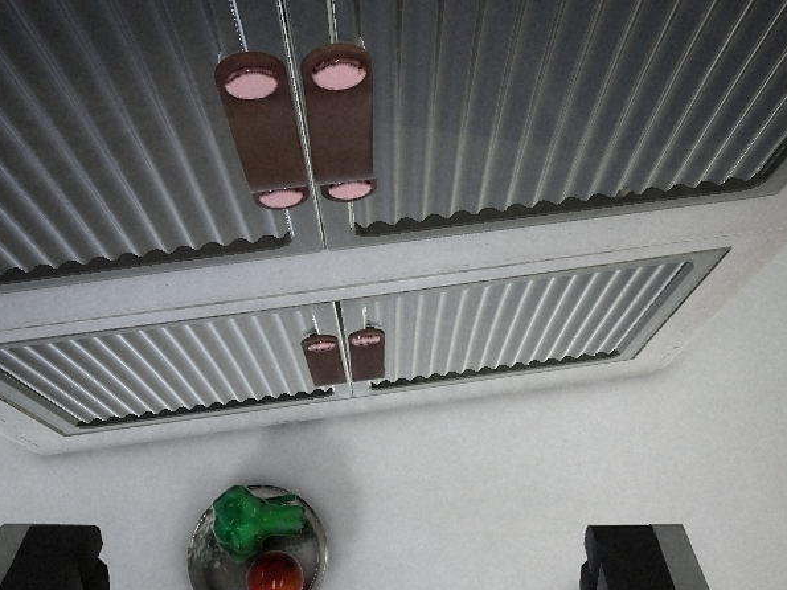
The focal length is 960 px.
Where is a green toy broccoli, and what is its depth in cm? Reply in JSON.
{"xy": [246, 521], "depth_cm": 63.3}
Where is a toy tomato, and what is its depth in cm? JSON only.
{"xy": [270, 572], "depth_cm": 63.1}
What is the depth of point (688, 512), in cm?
68.4
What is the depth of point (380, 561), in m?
0.672
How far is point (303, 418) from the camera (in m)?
0.697
